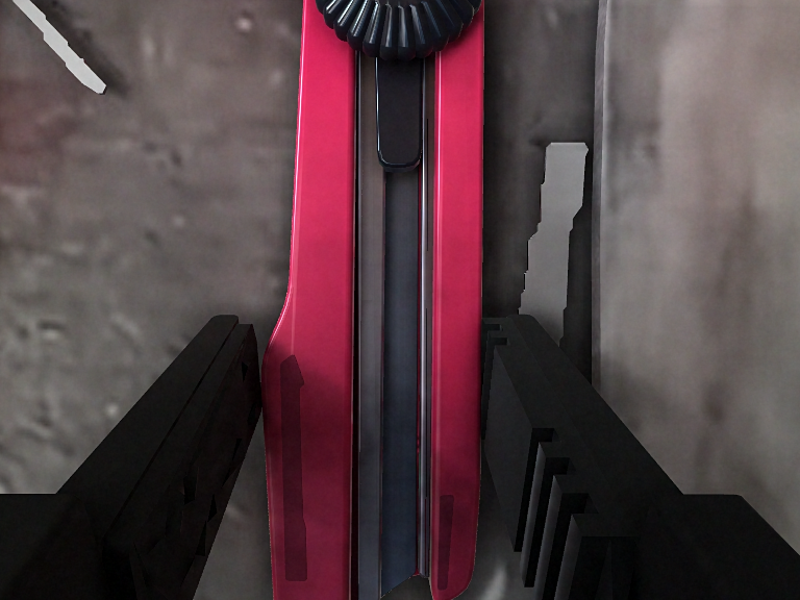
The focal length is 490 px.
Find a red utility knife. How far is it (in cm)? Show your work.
Location: (334, 492)
Endpoints: (285, 299), (482, 300)
Span in the image = √((482 - 285)² + (300 - 299)²) = 197 px
Actual span ≈ 2.7 cm
Depth = focal length × actual span / span in the image = 490 × 2.7 / 197 = 6.7 cm
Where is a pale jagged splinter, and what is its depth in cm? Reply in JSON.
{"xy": [97, 83], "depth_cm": 7.5}
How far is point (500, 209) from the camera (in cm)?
7.9
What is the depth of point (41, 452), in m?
0.078
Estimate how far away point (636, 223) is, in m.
0.074
